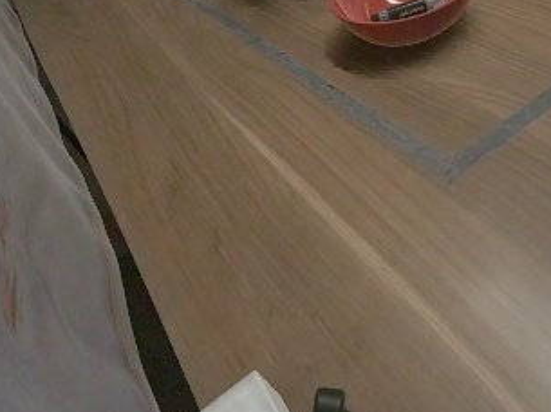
(1) Tell me how far into the scene pixel 91,127 sits, measured from the camera. Give it in cm.
Solution: roughly 65.7 cm
(2) Which is closer to where the photo was taken from, pixel 497,187 or pixel 537,65?
Solution: pixel 497,187
(3) distance from camera to pixel 333,309 (cm)?
Solution: roughly 35.5 cm
(4) For this image, determine the depth of pixel 214,340. Give it in cm.
Solution: roughly 37.7 cm
(5) What's the distance to pixel 481,346 from the camera position (cm)?
Solution: roughly 29.8 cm
(6) I'd like to know the distance between pixel 537,65 and pixel 214,340. Give it in cm.
Solution: roughly 36.9 cm
(7) For this image, determine the depth of pixel 138,6. Give it in cm.
Solution: roughly 88.5 cm
